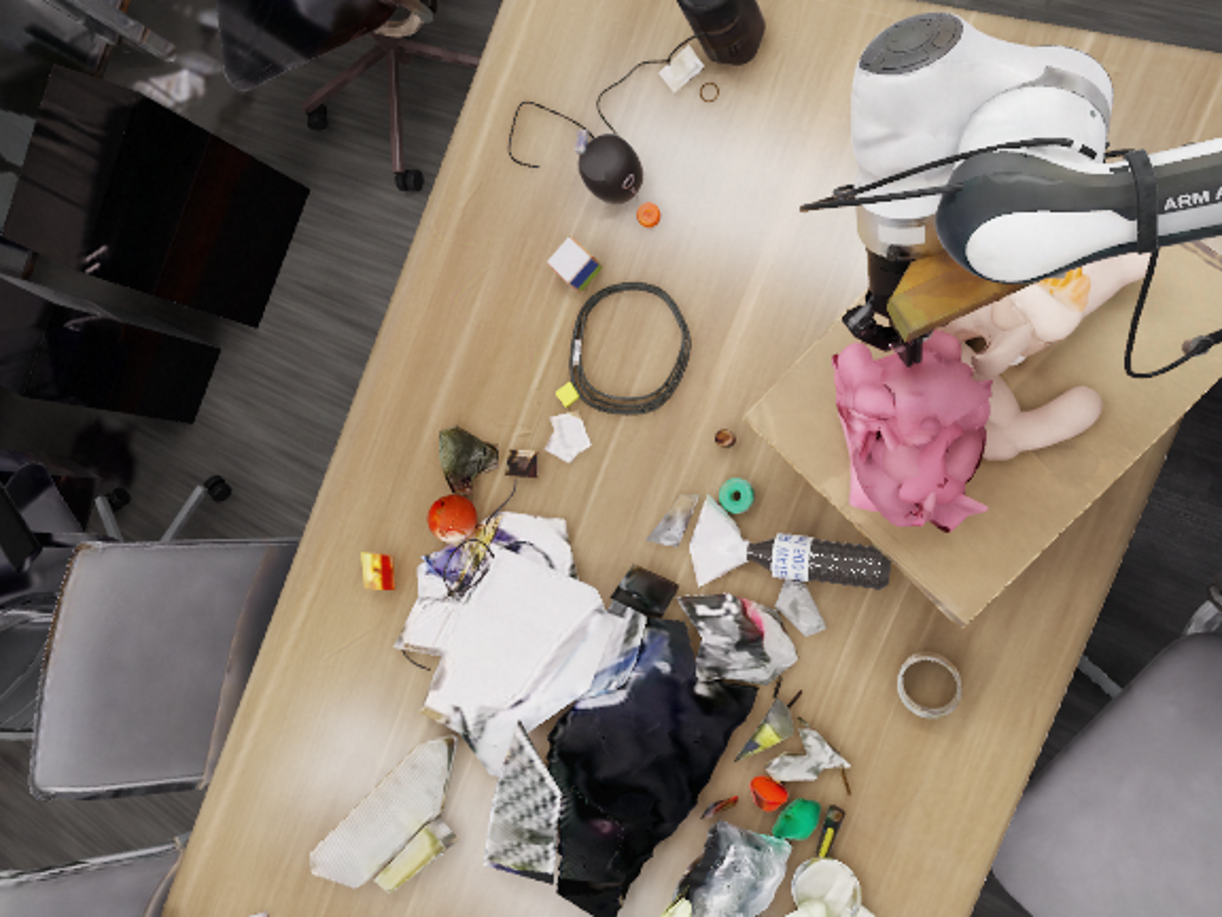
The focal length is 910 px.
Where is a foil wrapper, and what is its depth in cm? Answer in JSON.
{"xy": [754, 633], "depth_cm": 132.3}
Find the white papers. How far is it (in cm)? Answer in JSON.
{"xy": [546, 656], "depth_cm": 140.6}
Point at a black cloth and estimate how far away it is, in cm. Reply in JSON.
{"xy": [633, 769], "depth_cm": 132.4}
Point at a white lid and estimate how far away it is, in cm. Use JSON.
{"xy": [841, 886], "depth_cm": 125.5}
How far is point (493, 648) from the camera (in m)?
1.456
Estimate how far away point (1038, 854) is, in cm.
131.1
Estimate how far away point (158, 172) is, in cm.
216.7
